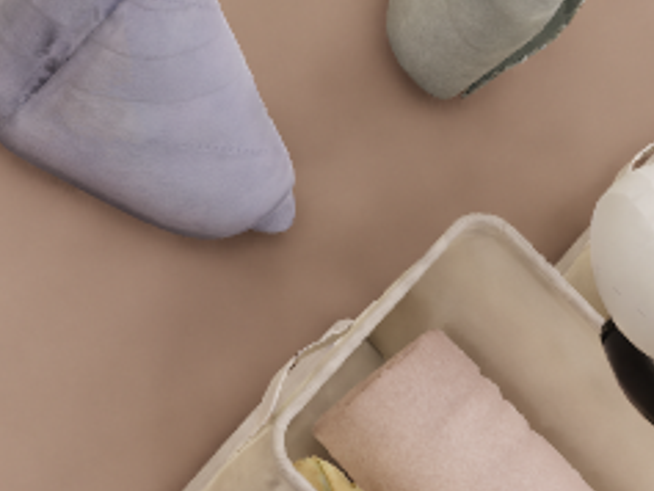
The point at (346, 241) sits 3.3 m from the camera.
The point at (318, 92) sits 3.3 m from the camera.
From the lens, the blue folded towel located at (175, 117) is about 3.1 m away.
